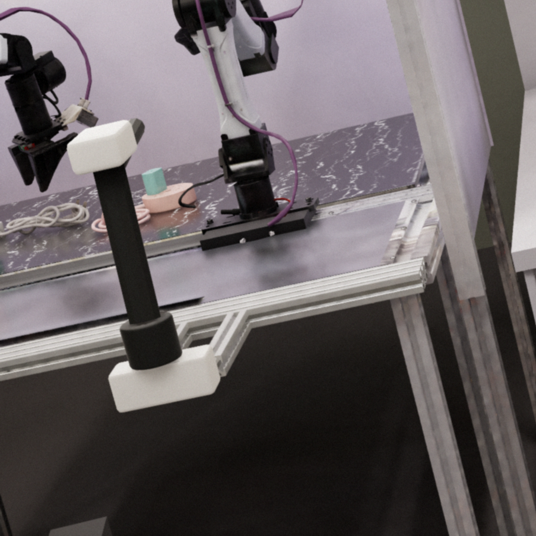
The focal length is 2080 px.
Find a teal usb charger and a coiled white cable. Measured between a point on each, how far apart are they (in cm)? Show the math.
Teal usb charger: at (156, 183), depth ≈ 393.9 cm
Coiled white cable: at (69, 221), depth ≈ 397.3 cm
Offset across the image ≈ 18.3 cm
Depth offset = 397.3 - 393.9 = 3.4 cm
Straight-line distance = √(offset across the image² + depth offset²) = √(18.3² + 3.4²) = 18.6 cm
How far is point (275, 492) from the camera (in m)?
4.557
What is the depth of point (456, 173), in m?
3.186
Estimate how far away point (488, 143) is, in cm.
426.8
